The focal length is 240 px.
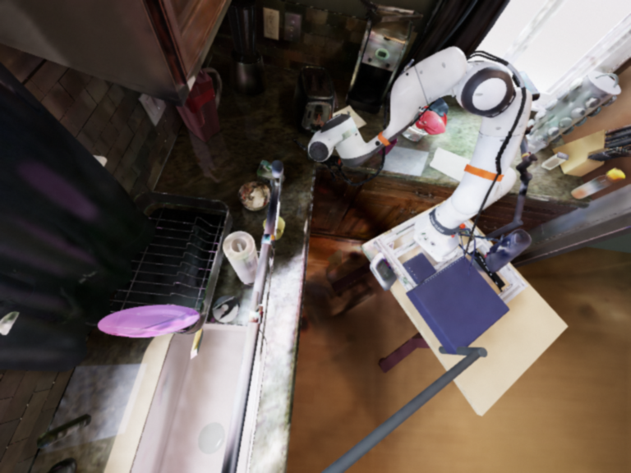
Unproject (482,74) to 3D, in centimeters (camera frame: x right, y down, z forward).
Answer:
(39.6, -38.5, 56.0)

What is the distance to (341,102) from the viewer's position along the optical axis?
129.8 cm

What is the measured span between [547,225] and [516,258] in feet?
1.048

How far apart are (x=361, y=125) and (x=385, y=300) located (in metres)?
1.271

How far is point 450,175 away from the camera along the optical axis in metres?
1.194

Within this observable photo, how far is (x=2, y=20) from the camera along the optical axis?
1.246 feet

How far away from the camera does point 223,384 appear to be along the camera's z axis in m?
0.884

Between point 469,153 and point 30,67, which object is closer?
point 30,67

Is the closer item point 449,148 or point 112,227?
point 112,227

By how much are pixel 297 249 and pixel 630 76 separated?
74.83 inches

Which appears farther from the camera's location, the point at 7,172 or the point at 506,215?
the point at 506,215

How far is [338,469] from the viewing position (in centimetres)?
49.9

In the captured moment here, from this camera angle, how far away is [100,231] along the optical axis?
609 millimetres

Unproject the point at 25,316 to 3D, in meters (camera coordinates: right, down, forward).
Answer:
(-0.601, 0.166, 0.490)

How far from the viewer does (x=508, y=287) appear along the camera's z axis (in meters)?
1.090

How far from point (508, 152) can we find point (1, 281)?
1.189 meters

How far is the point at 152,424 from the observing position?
687 mm

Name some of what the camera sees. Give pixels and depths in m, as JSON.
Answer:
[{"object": "spice rack", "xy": [597, 91], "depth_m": 1.106}, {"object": "red pitcher", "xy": [206, 124], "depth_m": 0.993}, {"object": "purple plate", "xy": [134, 327], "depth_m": 0.567}, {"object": "knife block", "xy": [584, 146], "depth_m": 1.247}, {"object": "blender", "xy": [250, 74], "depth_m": 1.133}]
